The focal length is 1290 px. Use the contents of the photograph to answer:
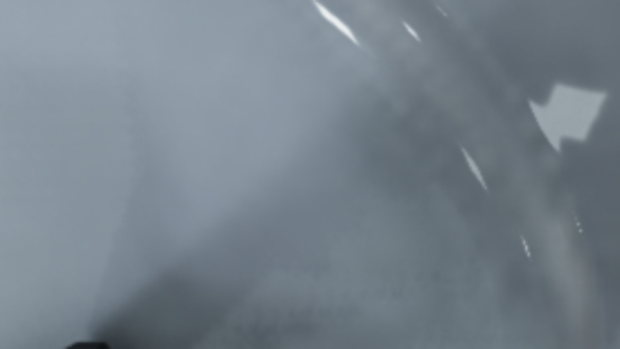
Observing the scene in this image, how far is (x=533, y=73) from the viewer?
0.131m

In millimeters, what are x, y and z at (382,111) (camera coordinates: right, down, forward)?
(7, -6, 132)

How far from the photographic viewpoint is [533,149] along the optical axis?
0.134 metres

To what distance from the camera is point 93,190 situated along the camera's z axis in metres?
0.149

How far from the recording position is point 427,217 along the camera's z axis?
13.7 cm

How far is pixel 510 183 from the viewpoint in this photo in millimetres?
134

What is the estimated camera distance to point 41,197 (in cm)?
15.2

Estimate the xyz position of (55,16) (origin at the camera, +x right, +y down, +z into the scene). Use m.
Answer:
(-0.026, -0.016, 0.139)

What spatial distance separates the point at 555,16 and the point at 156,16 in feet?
0.133

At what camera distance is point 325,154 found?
0.137m

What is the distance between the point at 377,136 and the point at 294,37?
0.013m

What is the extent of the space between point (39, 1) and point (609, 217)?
0.210ft

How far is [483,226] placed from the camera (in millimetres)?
136

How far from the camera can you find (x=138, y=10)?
0.135 meters

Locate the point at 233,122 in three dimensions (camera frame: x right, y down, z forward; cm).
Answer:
(-0.8, -0.5, 13.9)
